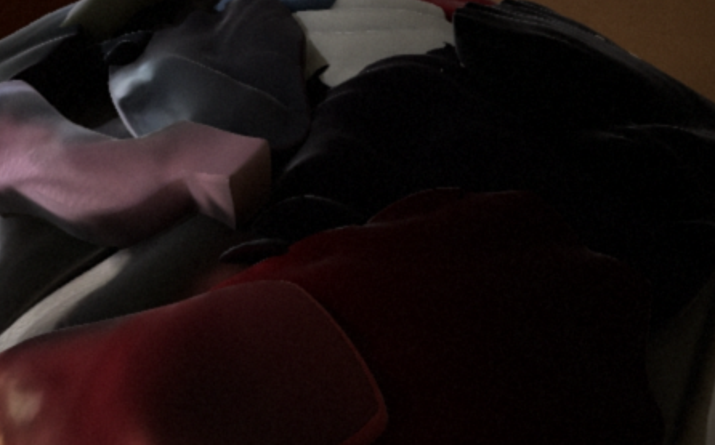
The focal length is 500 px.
**Question:** Tell which is farther away: the surface at (589, 159) or the surface at (345, 261). Answer in a sentence.
**Answer:** The surface at (589, 159) is the farther one.

**Question:** whether the surface at (449, 348) is farther from the viewer than the surface at (310, 351)
Write 1 for yes and 0 for no.
**Answer:** 1

**Question:** Work out how far the surface at (444, 218) is from the surface at (635, 5). In inches, please. Tell me briefly.
**Answer:** Best guess: 17.9 in.

**Question:** Need depth of the surface at (635, 5) from the camera. In inches, please. Tell me briefly.
**Answer:** 20.4 in.

**Question:** How far is the surface at (68, 357) away from the surface at (310, 351), in inches? Tell me briefly.
**Answer:** Just about 2.9 in.

**Question:** Which is at less depth: the surface at (68, 357) or the surface at (444, 218)? Answer in a sentence.
**Answer:** The surface at (68, 357) sits closer.

